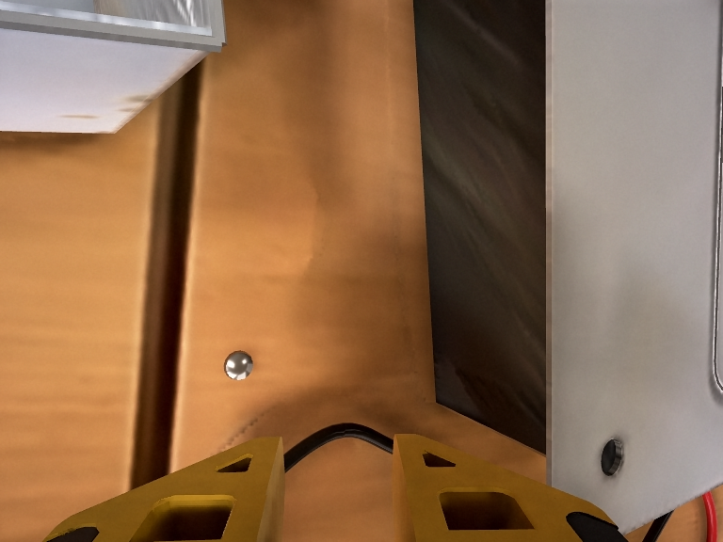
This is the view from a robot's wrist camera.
[request] What's the depth to the surface at 578,454, in millimeters? Number only.
[reply] 109
[request] Please report the distance between the lens and the screw seen at 239,364. Report lengths in millimeters. Number only.
[reply] 133
[request] Please give distance of the screw seen at 239,364 from the surface at 422,486. Report lengths in millimeters. Number only.
[reply] 73
